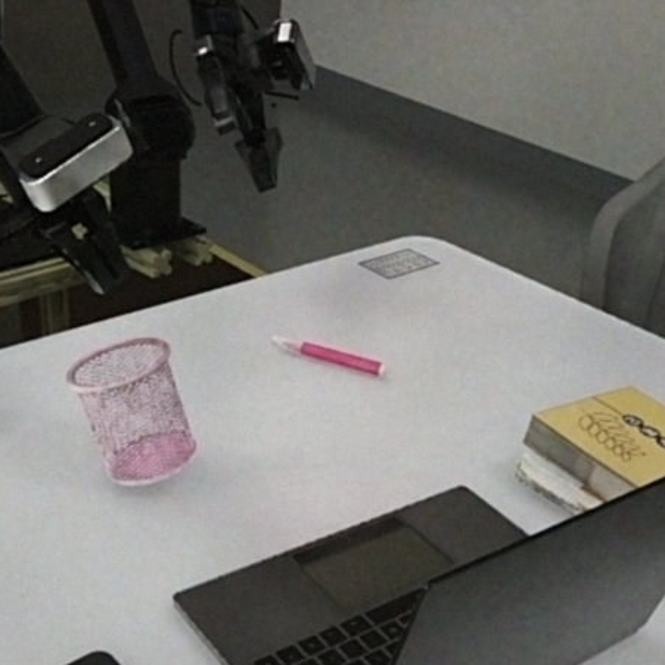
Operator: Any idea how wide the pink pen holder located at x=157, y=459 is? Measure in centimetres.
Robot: 7.5
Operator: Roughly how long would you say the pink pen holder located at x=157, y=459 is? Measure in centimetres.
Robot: 12.5
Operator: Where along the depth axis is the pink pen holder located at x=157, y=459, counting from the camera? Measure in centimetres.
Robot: 85.2
